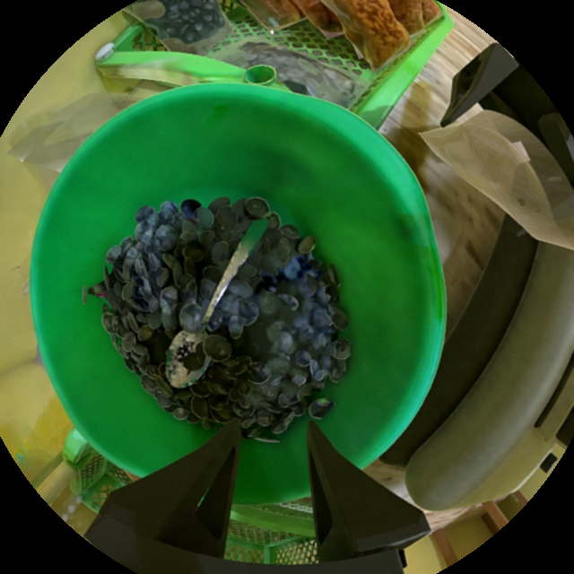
Prompt: distance from camera to the surface at (192, 122)?
Response: approximately 11.7 centimeters

Prompt: distance from camera to the clear plastic bag @ (466, 148)?
Response: approximately 7.2 centimeters

Prompt: distance from camera to the surface at (283, 437)?
Response: approximately 19.5 centimeters

Prompt: distance from camera to the metal spoon @ (175, 378)?
Response: approximately 17.0 centimeters

Prompt: distance from camera to the dark disc @ (255, 369)?
Response: approximately 19.4 centimeters

Prompt: distance from camera to the surface at (208, 115)?
Response: approximately 11.0 centimeters

Prompt: Can you estimate how far the metal spoon @ (175, 378) is from the clear plastic bag @ (466, 148)?
Response: approximately 26.5 centimeters

Prompt: Which one is closer up, the surface at (497, 397) or the surface at (504, 316)?
Response: the surface at (497, 397)

